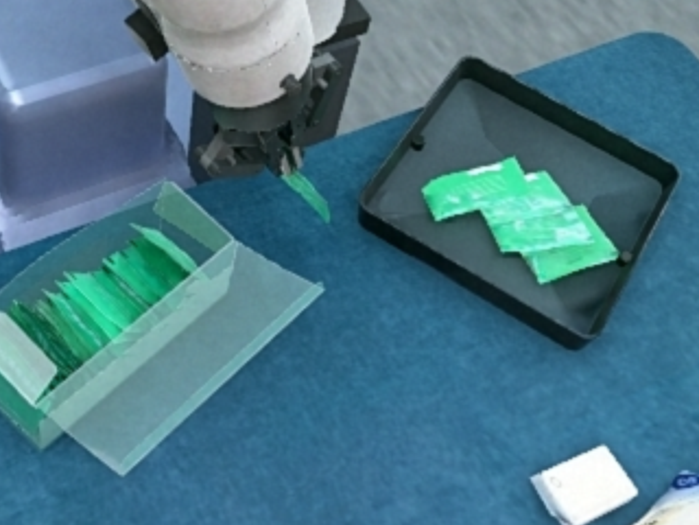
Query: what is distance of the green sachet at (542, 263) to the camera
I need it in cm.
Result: 110.5
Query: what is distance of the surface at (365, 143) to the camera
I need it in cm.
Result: 116.7
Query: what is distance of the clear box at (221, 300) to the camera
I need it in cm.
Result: 90.2
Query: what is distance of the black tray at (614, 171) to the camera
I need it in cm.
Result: 120.2
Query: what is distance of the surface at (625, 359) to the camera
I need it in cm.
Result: 107.2
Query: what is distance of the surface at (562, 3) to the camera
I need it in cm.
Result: 247.9
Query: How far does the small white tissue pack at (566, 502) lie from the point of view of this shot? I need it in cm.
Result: 95.0
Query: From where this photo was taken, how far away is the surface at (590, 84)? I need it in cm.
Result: 128.1
